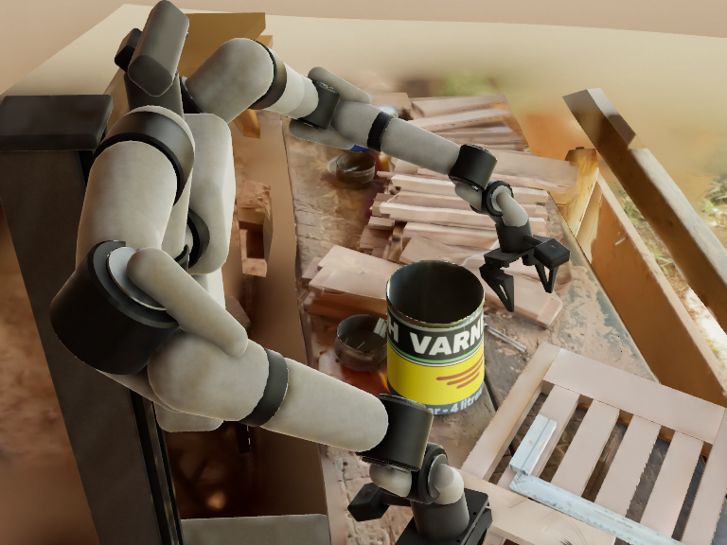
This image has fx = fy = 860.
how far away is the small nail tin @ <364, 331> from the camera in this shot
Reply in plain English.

Measured from the camera, the small nail tin @ <364, 331> is 1.55 meters away.

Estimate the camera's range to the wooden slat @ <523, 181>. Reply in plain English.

In camera coordinates, the wooden slat @ <523, 181> has a depth of 1.86 meters.

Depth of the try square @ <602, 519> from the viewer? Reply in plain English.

From the lens, the try square @ <602, 519> is about 1.19 meters away.

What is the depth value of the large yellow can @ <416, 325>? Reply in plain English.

The scene depth at the large yellow can @ <416, 325> is 1.29 meters.

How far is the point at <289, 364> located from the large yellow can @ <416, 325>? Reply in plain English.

Between the point at <289, 364> and the large yellow can @ <416, 325>, the distance is 0.60 meters.

